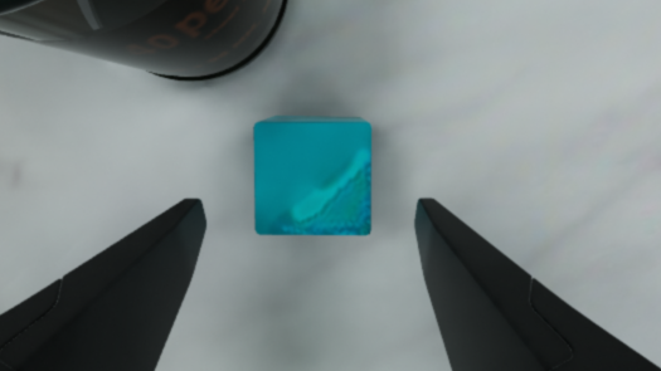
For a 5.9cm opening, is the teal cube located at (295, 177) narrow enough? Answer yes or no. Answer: Yes
